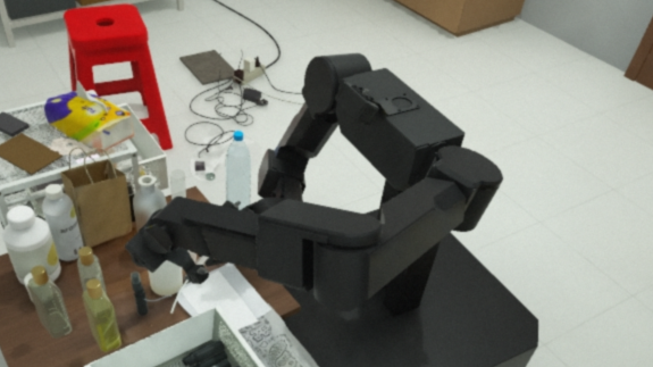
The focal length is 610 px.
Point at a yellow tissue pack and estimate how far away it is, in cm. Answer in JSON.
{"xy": [92, 130], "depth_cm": 143.1}
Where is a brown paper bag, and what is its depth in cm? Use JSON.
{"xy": [111, 208], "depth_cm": 143.2}
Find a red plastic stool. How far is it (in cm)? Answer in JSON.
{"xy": [111, 39], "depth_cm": 209.4}
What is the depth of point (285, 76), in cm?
288.8
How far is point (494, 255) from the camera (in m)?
2.115
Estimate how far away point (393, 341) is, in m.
1.522
